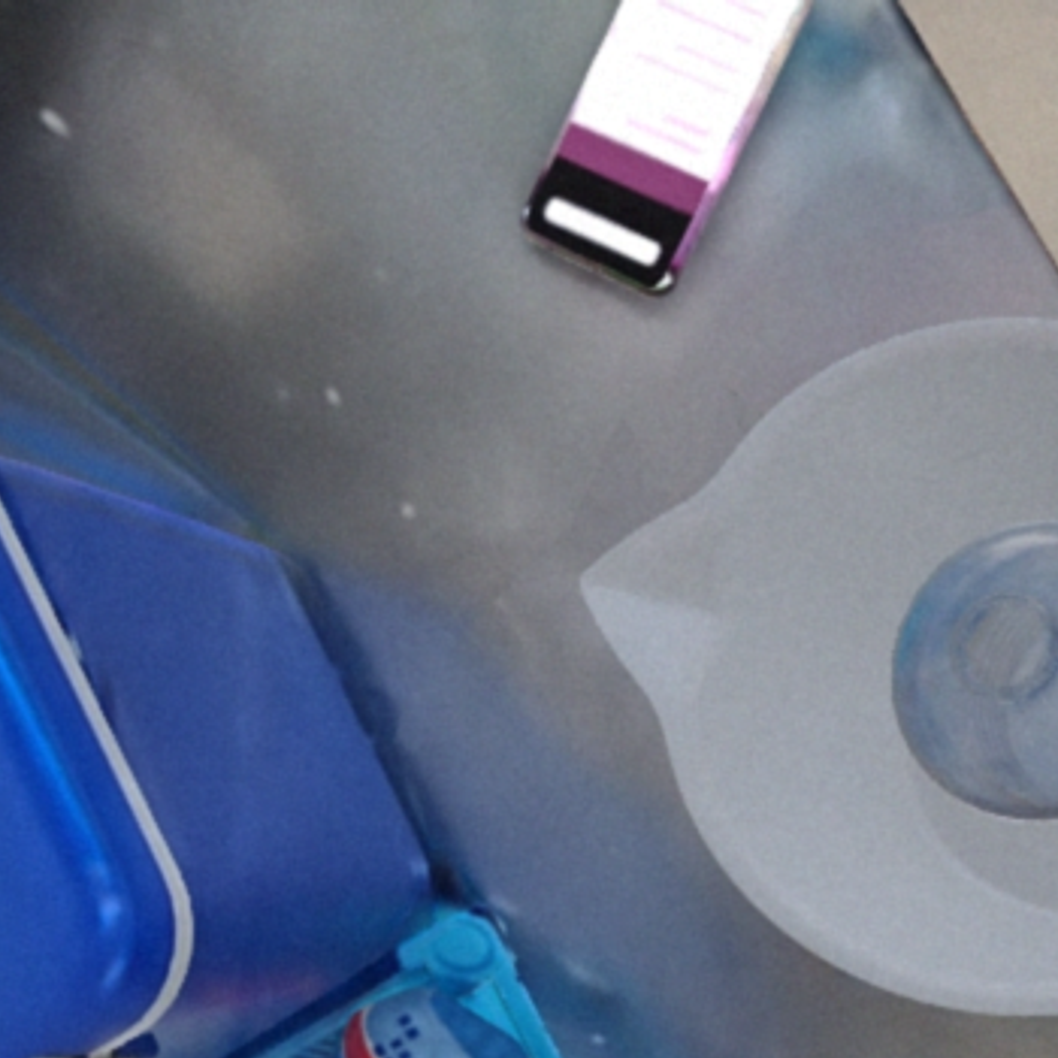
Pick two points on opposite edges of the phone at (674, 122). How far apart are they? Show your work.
Actual size ≈ 7.7 cm
Opposite edges: (583, 79), (738, 153)
Size in the image = √((738 − 583)² + (153 − 79)²) = 172 px
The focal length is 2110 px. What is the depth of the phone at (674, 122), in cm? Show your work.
Depth = focal length × actual size ÷ size in the image = 2110 × 7.7 ÷ 172 = 94.5 cm
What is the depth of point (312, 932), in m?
0.78
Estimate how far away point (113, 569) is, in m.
0.74
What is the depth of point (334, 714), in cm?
87.4
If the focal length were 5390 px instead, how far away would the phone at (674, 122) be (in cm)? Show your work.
Depth = focal length × actual size ÷ size in the image = 5390 × 7.7 ÷ 172 = 241.3 cm
